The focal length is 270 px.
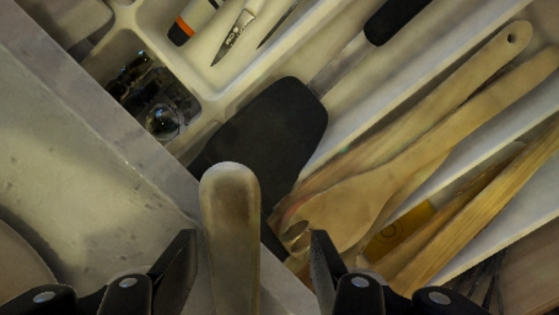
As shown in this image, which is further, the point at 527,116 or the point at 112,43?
the point at 527,116

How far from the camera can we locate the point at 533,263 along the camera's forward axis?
0.271 meters

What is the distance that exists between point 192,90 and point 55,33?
9.8 cm

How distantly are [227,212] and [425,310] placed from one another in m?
0.078

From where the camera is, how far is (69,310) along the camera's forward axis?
0.066 m

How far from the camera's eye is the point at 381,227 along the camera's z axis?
0.262 m

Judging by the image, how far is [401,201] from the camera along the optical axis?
0.837 feet

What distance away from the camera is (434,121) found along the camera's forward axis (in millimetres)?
254

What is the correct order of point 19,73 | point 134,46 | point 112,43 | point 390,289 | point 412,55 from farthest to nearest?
point 412,55
point 134,46
point 112,43
point 19,73
point 390,289

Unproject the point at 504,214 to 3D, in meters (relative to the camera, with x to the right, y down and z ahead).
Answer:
(0.235, 0.060, 0.289)

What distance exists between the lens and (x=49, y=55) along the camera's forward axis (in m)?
0.125

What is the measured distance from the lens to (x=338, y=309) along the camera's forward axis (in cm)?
6.4

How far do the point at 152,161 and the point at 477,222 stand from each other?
0.304m

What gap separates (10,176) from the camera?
0.120 metres

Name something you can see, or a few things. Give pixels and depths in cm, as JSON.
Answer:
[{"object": "wooden fork", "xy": [333, 212], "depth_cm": 24.4}, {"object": "wooden turner", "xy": [521, 36], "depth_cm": 25.2}, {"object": "wooden spatula", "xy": [492, 206], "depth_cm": 27.3}, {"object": "black spatula", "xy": [300, 124], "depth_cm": 25.1}, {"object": "wooden utensil", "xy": [396, 256], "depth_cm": 27.2}]

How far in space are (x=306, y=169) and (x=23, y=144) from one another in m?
0.190

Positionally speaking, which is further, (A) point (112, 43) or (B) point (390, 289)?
(A) point (112, 43)

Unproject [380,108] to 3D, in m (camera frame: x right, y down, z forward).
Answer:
(0.085, -0.041, 0.232)
